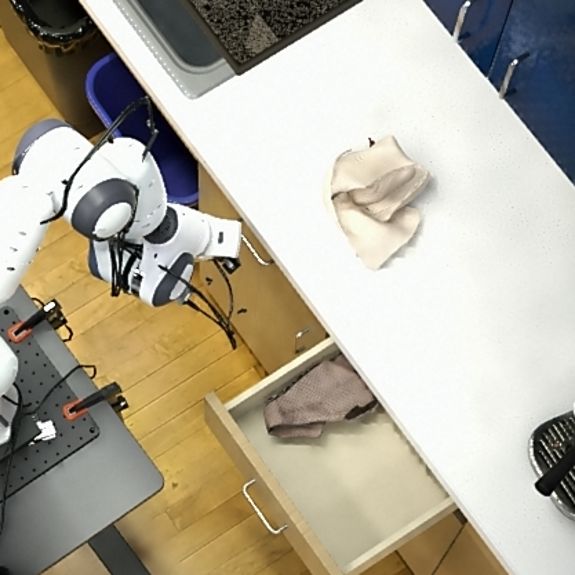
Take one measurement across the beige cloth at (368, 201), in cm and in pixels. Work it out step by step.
Actual span ≈ 18.0 cm
Opposite edges: (338, 228), (414, 162)
Span in the image = √((414 - 338)² + (228 - 162)²) = 101 px
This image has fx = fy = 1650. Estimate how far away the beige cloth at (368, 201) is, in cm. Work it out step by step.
Depth = focal length · actual span / span in the image = 1650 · 18.0 / 101 = 294.1 cm
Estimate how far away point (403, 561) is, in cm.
365.5
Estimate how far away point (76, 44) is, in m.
3.56
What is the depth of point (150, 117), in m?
2.48
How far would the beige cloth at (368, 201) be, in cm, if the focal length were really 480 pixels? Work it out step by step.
Depth = focal length · actual span / span in the image = 480 · 18.0 / 101 = 85.5 cm
